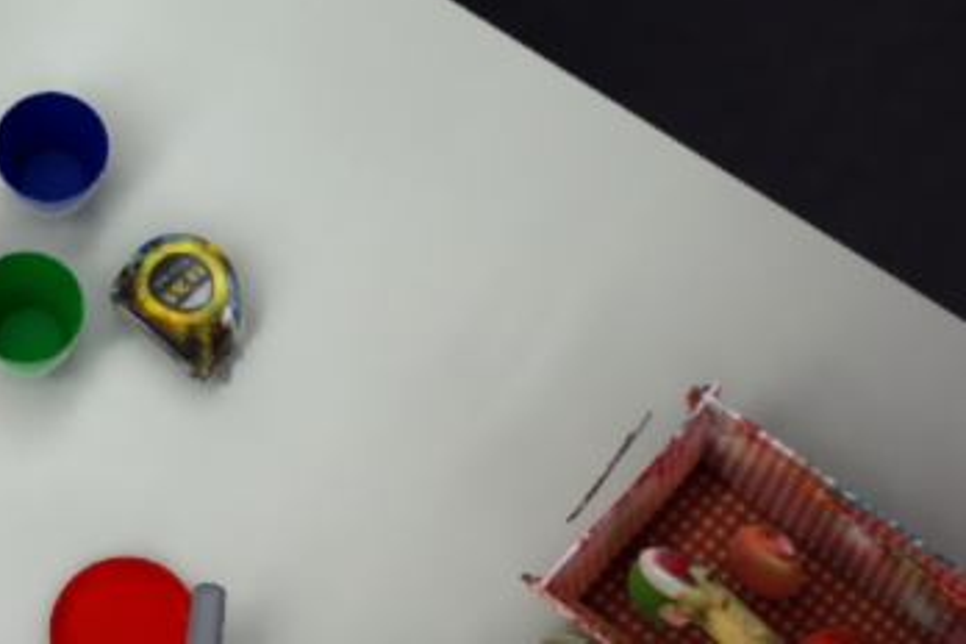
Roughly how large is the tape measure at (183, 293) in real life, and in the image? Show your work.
Actual span ≈ 9.2 cm
Endpoints: (136, 251), (238, 342)
Span in pixels = √((238 - 136)² + (342 - 251)²) = 137 px
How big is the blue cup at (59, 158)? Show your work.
Actual span ≈ 8.1 cm
Endpoints: (9, 108), (92, 191)
Span in pixels = √((92 - 9)² + (191 - 108)²) = 117 px
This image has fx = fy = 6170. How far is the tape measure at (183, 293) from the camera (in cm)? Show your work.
Depth = focal length · actual span / span in pixels = 6170 · 9.2 / 137 = 414.3 cm
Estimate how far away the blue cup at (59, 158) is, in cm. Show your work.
Depth = focal length · actual span / span in pixels = 6170 · 8.1 / 117 = 427.2 cm
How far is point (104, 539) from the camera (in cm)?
412.1
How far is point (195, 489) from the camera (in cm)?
413.1
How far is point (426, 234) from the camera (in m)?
4.187
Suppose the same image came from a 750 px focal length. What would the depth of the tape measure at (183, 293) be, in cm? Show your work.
Depth = focal length · actual span / span in pixels = 750 · 9.2 / 137 = 50.4 cm
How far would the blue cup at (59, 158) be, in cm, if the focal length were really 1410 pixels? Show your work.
Depth = focal length · actual span / span in pixels = 1410 · 8.1 / 117 = 97.6 cm
